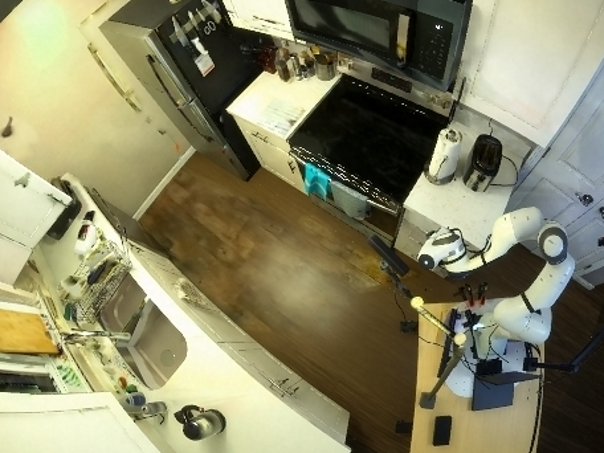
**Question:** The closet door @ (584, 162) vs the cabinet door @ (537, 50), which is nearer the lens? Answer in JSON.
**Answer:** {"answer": "cabinet door"}

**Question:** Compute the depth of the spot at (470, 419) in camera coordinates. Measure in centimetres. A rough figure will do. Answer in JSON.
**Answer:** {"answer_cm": 114}

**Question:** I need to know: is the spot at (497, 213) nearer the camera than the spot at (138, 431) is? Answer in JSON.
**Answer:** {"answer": false}

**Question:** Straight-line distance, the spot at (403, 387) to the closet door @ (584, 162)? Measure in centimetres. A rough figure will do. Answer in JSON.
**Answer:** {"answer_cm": 184}

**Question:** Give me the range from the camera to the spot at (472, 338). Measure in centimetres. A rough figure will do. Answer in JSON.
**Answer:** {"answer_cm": 127}

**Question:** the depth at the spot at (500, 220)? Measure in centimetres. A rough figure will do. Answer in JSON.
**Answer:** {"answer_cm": 93}

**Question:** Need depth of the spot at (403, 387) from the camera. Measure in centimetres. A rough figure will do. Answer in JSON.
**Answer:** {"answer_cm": 199}

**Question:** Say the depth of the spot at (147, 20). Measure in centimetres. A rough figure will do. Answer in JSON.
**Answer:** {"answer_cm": 133}

